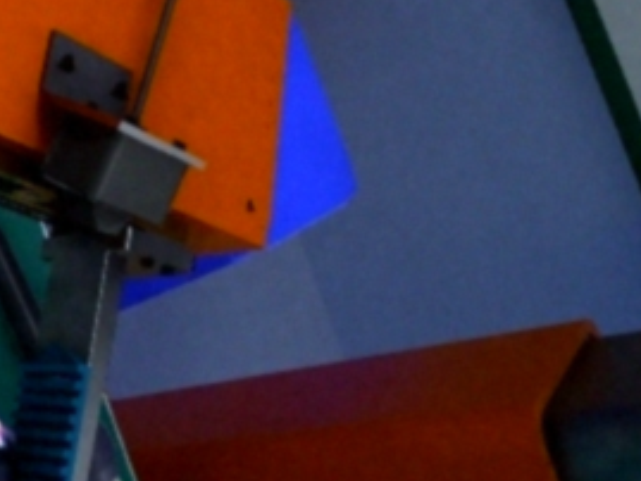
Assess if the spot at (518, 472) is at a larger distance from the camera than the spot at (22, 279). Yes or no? Yes.
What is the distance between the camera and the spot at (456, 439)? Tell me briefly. I'd estimate 0.473 m.
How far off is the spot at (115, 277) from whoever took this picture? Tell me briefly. About 0.235 m from the camera.
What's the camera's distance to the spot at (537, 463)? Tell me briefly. Looks like 0.455 m.
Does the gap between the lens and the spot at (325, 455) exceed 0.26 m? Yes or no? Yes.
